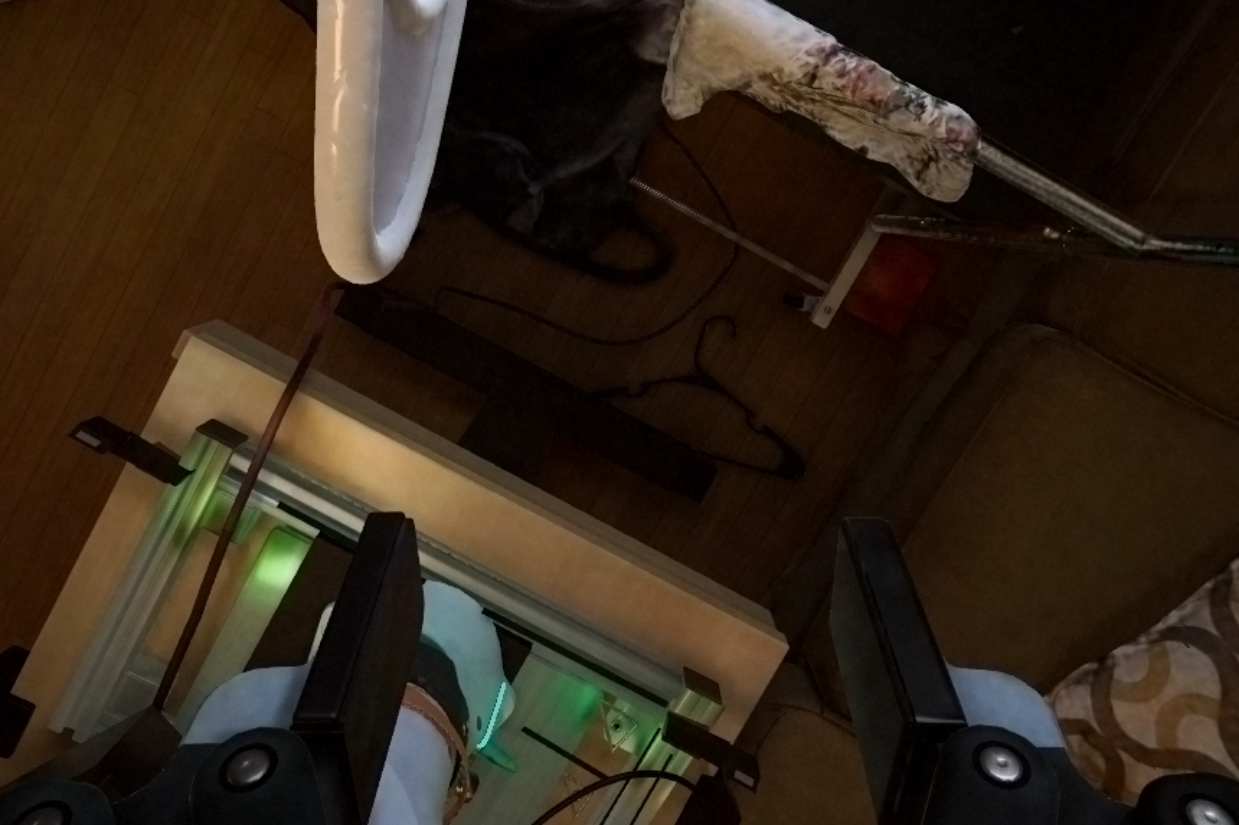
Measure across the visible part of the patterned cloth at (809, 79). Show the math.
Real span ≈ 25.0 cm
Edge pixels: (673, 37), (981, 132)
Span in the image = sqrt((981 - 673)^2 + (132 - 37)^2) = 322 px
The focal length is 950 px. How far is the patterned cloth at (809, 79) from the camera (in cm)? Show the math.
Depth = focal length * real span / span in the image = 950 * 25.0 / 322 = 73.8 cm
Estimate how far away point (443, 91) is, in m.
0.146
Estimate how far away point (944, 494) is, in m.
1.171
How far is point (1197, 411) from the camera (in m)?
1.136
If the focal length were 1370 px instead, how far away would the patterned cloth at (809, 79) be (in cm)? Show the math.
Depth = focal length * real span / span in the image = 1370 * 25.0 / 322 = 106.4 cm
